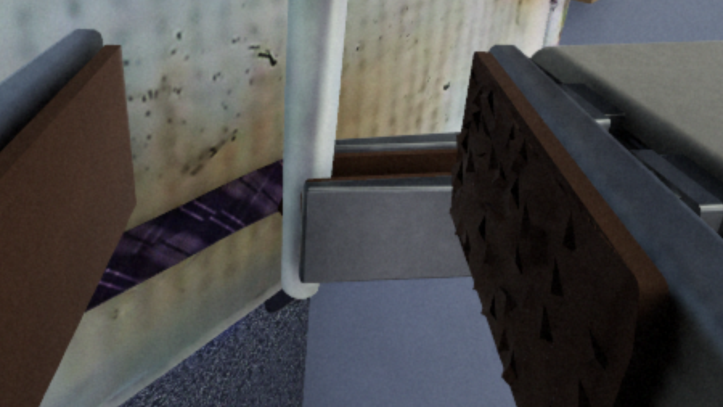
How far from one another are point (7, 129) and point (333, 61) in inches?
3.38

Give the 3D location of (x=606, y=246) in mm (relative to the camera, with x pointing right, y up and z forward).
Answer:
(17, -3, 47)

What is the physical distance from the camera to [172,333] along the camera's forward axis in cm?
41.6

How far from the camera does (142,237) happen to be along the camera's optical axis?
355 millimetres

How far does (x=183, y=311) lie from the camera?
0.417 m

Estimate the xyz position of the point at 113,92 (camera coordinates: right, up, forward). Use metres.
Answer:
(-0.031, 0.014, 0.075)

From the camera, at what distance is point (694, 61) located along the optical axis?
0.690 ft

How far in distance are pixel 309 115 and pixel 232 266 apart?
31.8 cm

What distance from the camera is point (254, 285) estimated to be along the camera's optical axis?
0.471m

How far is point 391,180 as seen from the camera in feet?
0.485

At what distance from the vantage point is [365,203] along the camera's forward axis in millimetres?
146

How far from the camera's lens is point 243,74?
37.5 centimetres

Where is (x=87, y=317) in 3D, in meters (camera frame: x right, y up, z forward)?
(-0.152, -0.060, 0.351)

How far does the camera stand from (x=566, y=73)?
208 mm
